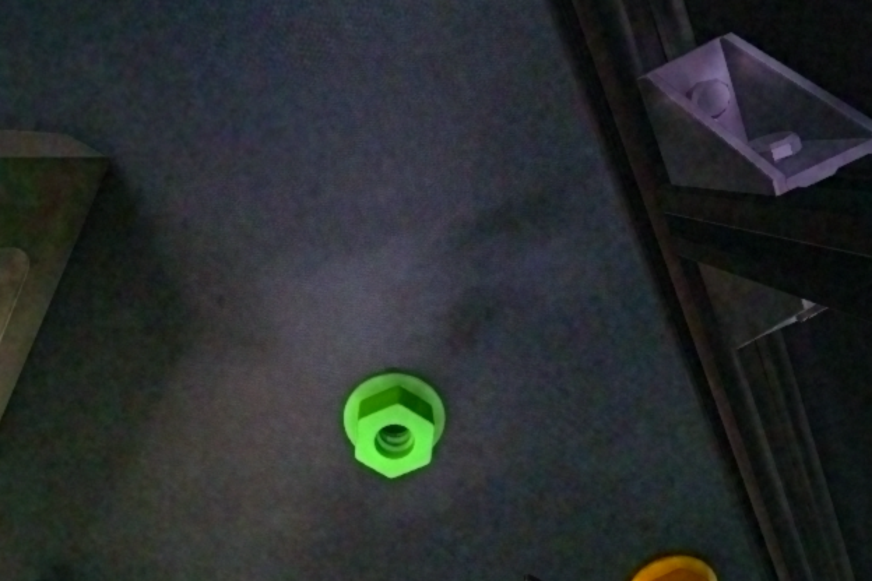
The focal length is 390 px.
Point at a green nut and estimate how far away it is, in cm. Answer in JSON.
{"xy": [418, 397], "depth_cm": 13.1}
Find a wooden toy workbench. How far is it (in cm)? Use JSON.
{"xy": [35, 208], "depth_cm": 9.8}
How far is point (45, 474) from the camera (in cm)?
14.0
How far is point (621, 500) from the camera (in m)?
0.146
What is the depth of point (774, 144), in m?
0.075
